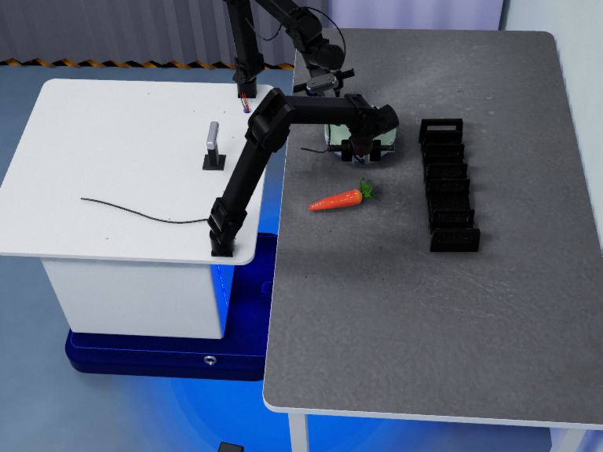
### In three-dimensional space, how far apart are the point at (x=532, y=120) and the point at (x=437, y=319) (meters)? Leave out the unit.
0.76

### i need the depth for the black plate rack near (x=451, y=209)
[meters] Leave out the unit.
2.12

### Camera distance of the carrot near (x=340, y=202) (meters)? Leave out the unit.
2.13

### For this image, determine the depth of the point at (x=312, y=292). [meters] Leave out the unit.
1.98

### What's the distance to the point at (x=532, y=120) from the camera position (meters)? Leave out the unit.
2.34

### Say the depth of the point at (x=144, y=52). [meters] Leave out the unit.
3.70

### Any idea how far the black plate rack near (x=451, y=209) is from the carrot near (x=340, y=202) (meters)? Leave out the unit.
0.29

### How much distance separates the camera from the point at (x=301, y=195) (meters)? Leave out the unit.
2.18

